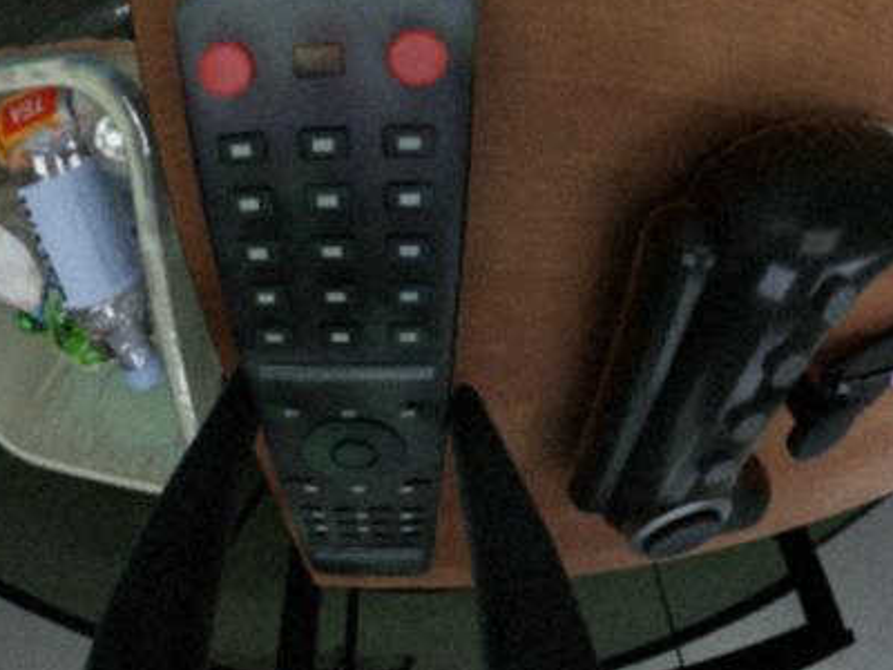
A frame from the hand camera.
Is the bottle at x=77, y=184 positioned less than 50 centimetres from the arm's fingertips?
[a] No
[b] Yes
[b] Yes
